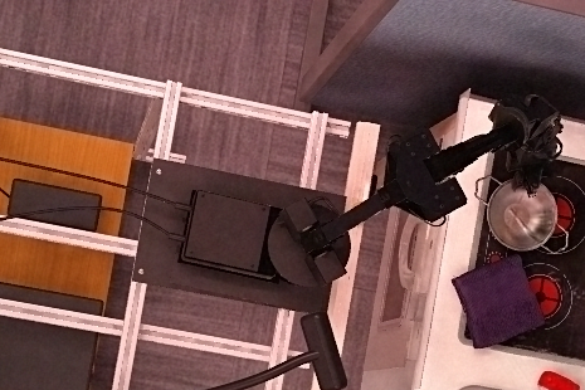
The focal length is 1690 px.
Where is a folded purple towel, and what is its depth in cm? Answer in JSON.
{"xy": [508, 297], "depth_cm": 225.8}
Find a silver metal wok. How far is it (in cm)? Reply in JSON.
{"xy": [521, 213], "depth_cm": 228.4}
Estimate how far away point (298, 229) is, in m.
2.082
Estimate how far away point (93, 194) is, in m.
2.663
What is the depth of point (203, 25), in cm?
283.4
